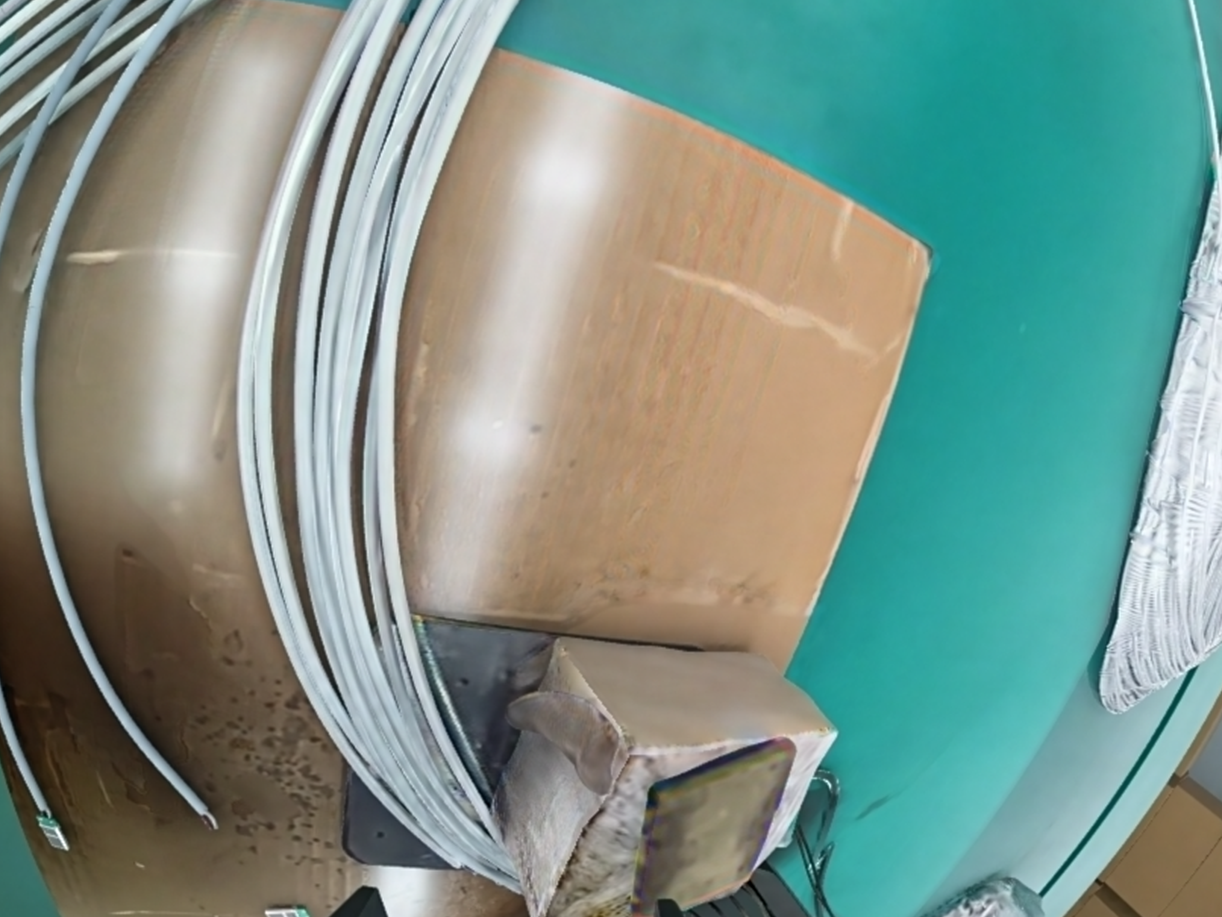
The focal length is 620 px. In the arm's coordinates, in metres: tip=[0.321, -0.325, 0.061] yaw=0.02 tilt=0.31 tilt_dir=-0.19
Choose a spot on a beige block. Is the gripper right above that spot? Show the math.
Beige block: at (575, 778)
Going straight down, the gripper lands at: (455, 676)
Error right in the image ≈ 0.026 m
Error up in the image ≈ -0.015 m
Image right, in the arm's axes = (cos(yaw), sin(yaw)) = (cos(0.02), sin(0.02)) = (1.000, 0.020)
Image up, in the arm's axes = (-sin(yaw), cos(yaw)) = (-0.020, 1.000)
Move = error right × image right + error up × image up = 0.026 × (1.000, 0.020) + (-0.015) × (-0.020, 1.000) = (0.026, -0.014) m
New position = tip + move = (0.321, -0.325) + (0.026, -0.014) = (0.347, -0.339) m
Length of the move = √(0.026² + (-0.014)²) = 0.030 m
Lined up (within 0.02 m)? 0.030 ≥ 0.02, so no
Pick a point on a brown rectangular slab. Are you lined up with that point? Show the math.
Brown rectangular slab: at (678, 845)
Going straight down, the gripper lands at: (455, 676)
Error right in the image ≈ 0.046 m
Error up in the image ≈ -0.024 m
Image right, in the arm's axes = (cos(yaw), sin(yaw)) = (cos(0.02), sin(0.02)) = (1.000, 0.020)
Image up, in the arm's axes = (-sin(yaw), cos(yaw)) = (-0.020, 1.000)
Move = error right × image right + error up × image up = 0.046 × (1.000, 0.020) + (-0.024) × (-0.020, 1.000) = (0.046, -0.023) m
New position = tip + move = (0.321, -0.325) + (0.046, -0.023) = (0.367, -0.348) m
Length of the move = √(0.046² + (-0.023)²) = 0.051 m
Lined up (within 0.02 m)? 0.051 ≥ 0.02, so no
